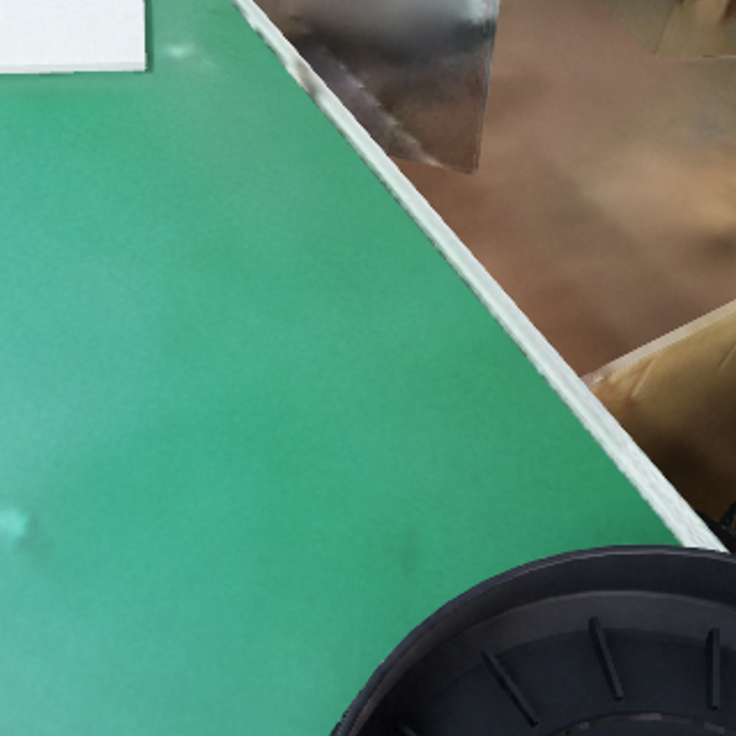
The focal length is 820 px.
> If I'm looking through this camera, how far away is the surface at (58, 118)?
14.2 in.
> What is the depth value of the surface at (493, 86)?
71.1 in.
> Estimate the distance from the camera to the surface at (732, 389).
18.9 in.
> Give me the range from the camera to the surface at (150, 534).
9.0 in.
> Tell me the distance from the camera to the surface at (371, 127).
28.5 in.
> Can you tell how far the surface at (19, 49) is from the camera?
15.2 in.
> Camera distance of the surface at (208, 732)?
7.6 in.
